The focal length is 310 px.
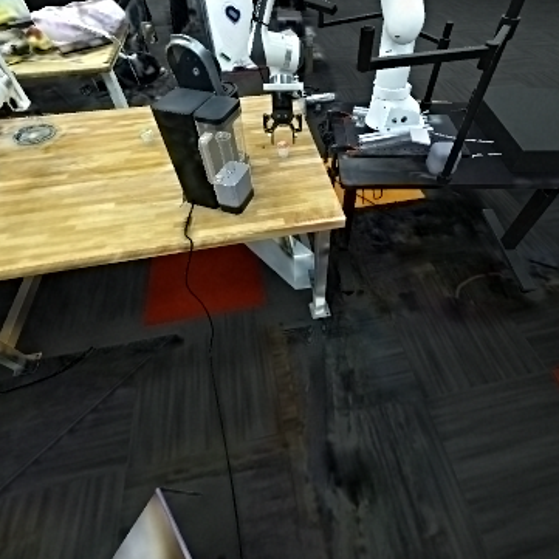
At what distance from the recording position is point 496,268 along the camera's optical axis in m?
1.66

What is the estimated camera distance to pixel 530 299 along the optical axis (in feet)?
5.03

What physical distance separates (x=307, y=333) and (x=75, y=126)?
1372 mm

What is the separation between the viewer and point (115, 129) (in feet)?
4.41

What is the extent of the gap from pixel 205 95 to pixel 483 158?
995mm

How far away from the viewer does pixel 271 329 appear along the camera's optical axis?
1.57 m

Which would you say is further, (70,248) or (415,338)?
(415,338)

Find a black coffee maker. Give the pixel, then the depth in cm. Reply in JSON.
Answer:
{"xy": [192, 175], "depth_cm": 92.1}

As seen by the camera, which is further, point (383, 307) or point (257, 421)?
point (383, 307)

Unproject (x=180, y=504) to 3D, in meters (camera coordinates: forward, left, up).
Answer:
(1.206, 0.340, -0.798)

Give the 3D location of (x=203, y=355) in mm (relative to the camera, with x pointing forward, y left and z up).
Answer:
(1524, 337, -346)

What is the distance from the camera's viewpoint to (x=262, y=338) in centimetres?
154.6

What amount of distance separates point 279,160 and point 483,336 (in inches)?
50.20

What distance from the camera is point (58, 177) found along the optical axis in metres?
1.17

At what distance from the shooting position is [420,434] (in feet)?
4.07

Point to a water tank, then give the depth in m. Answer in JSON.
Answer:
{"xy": [219, 155], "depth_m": 0.818}

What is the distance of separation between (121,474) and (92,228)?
932 mm

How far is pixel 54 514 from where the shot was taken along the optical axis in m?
1.23

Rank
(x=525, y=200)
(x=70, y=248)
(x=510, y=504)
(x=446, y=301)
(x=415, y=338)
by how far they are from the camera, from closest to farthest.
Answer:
(x=70, y=248) < (x=510, y=504) < (x=415, y=338) < (x=446, y=301) < (x=525, y=200)
